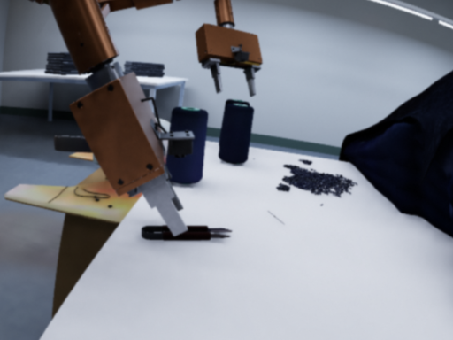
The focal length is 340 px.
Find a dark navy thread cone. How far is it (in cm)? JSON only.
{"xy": [234, 138], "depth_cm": 64.0}
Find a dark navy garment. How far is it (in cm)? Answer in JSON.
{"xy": [448, 99], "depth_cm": 51.8}
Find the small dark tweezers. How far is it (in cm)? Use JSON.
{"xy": [160, 235], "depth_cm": 34.3}
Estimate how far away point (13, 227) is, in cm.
139.5
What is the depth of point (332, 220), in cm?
48.4
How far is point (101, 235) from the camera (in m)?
0.759
